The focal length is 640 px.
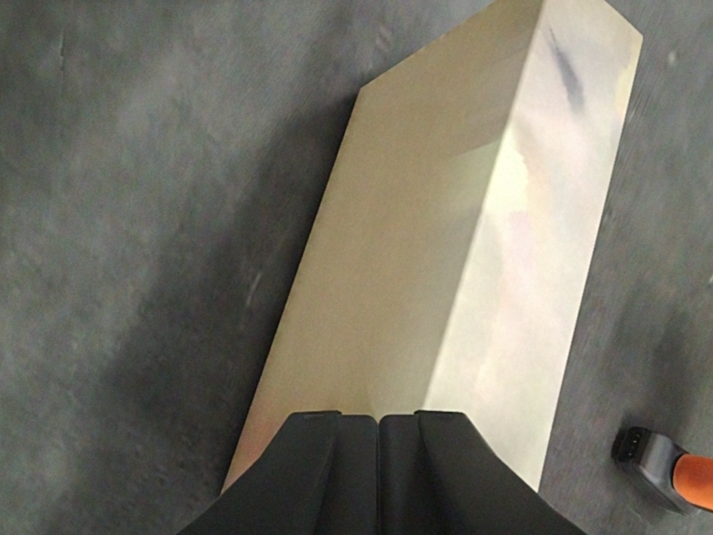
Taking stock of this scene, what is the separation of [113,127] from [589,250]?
218mm

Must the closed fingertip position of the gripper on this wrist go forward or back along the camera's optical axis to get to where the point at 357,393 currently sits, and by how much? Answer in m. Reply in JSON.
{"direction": "forward", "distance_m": 0.144}

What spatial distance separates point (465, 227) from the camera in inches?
8.31

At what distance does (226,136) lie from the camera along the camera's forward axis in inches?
12.83

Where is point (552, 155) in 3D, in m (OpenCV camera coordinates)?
(0.069, -0.040, 0.223)

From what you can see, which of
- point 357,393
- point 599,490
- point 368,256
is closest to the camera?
point 357,393

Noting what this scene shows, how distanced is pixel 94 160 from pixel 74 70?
1.64 inches

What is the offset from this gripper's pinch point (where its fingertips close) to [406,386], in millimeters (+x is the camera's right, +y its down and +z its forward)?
(13, 8, 118)

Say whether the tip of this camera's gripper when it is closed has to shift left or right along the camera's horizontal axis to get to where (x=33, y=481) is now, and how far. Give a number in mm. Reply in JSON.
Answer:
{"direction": "left", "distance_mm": 140}

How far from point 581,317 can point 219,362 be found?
10.16 inches

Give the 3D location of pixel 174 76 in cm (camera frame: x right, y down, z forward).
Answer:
(-8.9, -9.4, 31.5)

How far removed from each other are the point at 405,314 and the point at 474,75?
0.100 meters

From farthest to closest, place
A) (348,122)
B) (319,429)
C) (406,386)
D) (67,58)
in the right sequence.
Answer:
(348,122), (67,58), (406,386), (319,429)

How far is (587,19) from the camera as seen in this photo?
236 mm

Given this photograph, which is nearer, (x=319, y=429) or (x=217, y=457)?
(x=319, y=429)

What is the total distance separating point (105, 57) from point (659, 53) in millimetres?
420

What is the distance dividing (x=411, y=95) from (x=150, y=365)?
17.5cm

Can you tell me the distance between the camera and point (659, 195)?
0.494 meters

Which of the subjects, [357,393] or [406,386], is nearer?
[406,386]

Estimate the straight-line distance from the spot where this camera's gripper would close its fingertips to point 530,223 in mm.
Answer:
148

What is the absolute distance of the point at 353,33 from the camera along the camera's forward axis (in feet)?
1.205

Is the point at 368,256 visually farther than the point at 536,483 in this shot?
Yes

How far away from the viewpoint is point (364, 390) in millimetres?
226

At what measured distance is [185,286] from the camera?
311 millimetres

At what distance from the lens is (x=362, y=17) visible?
371 millimetres

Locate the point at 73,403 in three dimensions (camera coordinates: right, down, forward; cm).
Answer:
(-12.4, 6.0, 28.4)

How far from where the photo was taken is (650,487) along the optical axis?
436 mm
